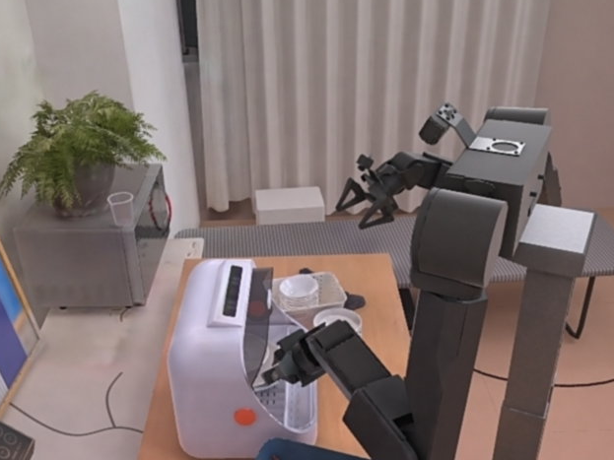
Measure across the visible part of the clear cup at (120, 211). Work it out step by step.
True size: about 9.1 cm
Endpoints: (120, 193), (121, 226)
Size in pixels = sqrt((121 - 120)^2 + (226 - 193)^2) = 33 px
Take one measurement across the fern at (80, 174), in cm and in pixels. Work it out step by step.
True size: about 34.0 cm
Endpoints: (62, 215), (116, 100)
Size in pixels = sqrt((116 - 62)^2 + (215 - 100)^2) = 127 px
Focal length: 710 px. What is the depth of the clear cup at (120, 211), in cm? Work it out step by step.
Distance = focal length * true size / size in pixels = 710 * 9.1 / 33 = 195.8 cm
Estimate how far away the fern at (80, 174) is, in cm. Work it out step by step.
Distance = focal length * true size / size in pixels = 710 * 34.0 / 127 = 190.1 cm
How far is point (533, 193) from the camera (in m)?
1.074
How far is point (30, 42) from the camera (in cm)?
219.6
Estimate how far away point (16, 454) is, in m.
1.084
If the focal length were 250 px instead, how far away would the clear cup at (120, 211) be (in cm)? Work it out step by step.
Distance = focal length * true size / size in pixels = 250 * 9.1 / 33 = 68.9 cm
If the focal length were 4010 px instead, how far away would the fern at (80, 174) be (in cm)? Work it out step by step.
Distance = focal length * true size / size in pixels = 4010 * 34.0 / 127 = 1073.5 cm
